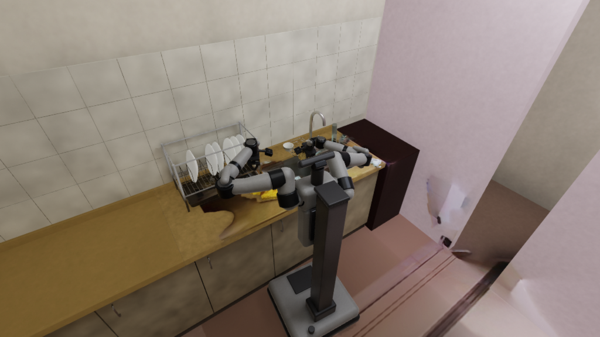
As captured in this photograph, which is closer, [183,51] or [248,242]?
[183,51]

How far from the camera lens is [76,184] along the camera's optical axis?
5.114ft

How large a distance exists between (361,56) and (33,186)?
7.283 ft

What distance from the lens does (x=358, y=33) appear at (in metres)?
2.126

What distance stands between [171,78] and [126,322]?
1317 mm

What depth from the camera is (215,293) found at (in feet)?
6.054

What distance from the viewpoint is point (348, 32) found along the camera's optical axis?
6.793 ft

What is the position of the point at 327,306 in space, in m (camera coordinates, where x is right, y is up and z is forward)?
(0.169, -0.853, 1.781)

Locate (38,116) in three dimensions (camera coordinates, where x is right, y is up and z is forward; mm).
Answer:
(-1190, 236, 1313)

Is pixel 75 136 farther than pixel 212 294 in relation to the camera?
No

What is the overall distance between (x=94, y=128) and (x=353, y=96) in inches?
72.79

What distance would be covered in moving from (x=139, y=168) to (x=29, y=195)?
0.510 meters

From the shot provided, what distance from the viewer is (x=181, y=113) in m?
1.682

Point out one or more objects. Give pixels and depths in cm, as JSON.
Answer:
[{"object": "metal dish rack", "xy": [176, 174], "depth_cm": 156.0}]

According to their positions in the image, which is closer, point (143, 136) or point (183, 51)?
point (183, 51)

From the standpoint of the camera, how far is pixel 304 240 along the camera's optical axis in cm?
150.4

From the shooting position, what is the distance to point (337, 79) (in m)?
2.246

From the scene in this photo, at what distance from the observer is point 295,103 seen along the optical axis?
2132mm
